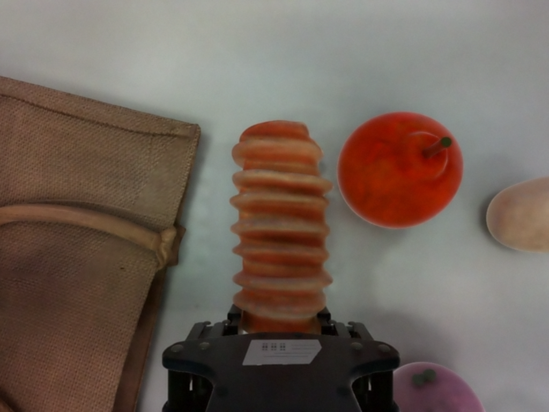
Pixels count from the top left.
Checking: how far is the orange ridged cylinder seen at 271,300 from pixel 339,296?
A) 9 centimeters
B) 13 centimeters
A) 9 centimeters
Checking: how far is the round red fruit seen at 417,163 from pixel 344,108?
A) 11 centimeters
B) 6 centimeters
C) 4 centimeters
A) 11 centimeters
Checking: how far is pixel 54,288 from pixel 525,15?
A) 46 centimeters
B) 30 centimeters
A) 46 centimeters
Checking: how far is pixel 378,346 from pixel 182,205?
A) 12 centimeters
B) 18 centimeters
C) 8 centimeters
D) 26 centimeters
B) 18 centimeters
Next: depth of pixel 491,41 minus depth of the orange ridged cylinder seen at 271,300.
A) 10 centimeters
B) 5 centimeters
A) 10 centimeters
